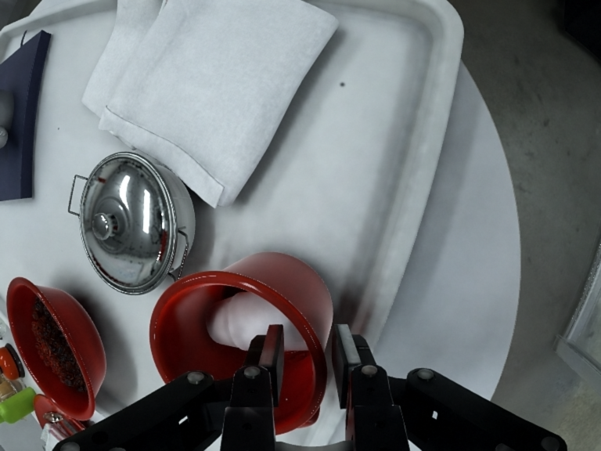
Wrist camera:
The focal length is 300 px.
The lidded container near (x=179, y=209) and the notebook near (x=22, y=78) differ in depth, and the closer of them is the lidded container.
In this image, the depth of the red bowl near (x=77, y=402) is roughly 22 cm.
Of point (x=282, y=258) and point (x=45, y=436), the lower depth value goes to point (x=282, y=258).
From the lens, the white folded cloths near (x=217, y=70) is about 17 cm away.
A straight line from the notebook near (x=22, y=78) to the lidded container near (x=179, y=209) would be 32 cm long.
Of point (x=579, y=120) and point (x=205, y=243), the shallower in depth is point (x=205, y=243).
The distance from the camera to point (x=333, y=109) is 18 cm.
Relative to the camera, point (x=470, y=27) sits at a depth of 76 cm.
